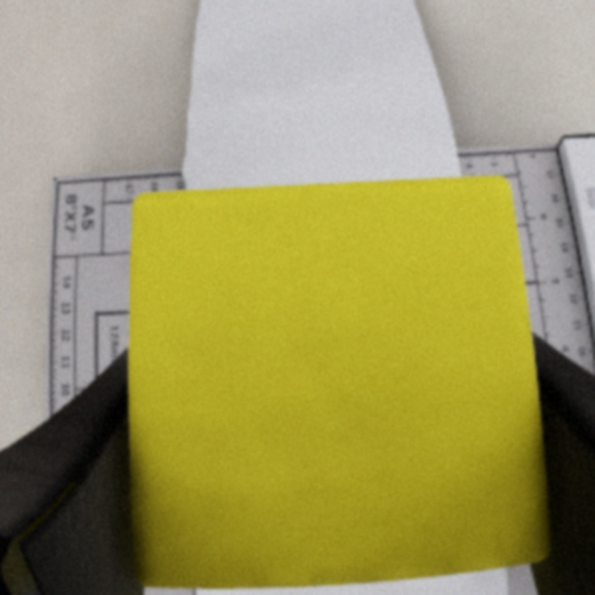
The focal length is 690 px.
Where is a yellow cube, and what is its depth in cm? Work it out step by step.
Position in the image: (378, 352)
Edge pixels: (129, 393), (536, 374)
Span in the image = sqrt((536 - 129)^2 + (393 - 374)^2) = 407 px
Actual span: about 5.9 cm
Depth = focal length * actual span / span in the image = 690 * 5.9 / 407 = 10.0 cm
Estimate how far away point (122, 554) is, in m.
0.089
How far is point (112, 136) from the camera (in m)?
0.312
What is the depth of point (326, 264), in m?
0.101
